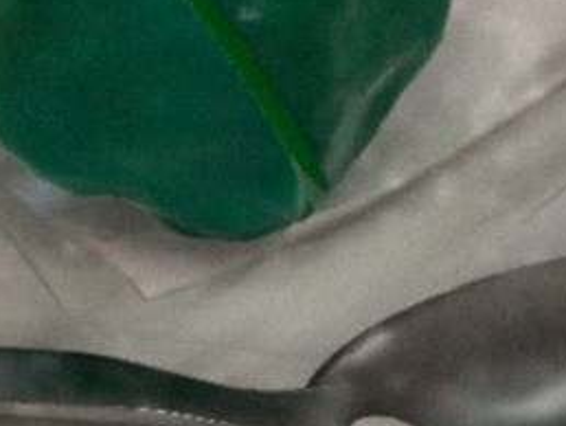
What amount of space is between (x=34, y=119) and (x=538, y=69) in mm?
61

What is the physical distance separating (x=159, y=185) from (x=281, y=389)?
26 mm

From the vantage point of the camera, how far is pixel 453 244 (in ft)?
1.456

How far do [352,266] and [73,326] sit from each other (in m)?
0.031

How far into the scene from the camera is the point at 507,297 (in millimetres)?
439

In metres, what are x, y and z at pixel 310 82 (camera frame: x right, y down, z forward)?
(0.003, -0.014, 0.425)

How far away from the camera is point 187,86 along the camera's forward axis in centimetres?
42.1

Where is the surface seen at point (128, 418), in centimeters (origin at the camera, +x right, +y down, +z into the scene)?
(-1.6, 2.2, 42.4)

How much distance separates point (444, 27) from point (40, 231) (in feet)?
0.163

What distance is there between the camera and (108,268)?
44.1cm

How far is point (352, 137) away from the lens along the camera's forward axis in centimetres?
44.3

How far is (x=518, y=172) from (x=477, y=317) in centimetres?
1.9

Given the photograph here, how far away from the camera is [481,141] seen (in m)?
0.452

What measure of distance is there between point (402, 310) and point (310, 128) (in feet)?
0.080

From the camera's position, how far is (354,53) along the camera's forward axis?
430 mm

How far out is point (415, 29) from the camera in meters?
0.438

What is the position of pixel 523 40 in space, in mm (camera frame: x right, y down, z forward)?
(27, -20, 460)

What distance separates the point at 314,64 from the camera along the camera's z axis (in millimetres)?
424
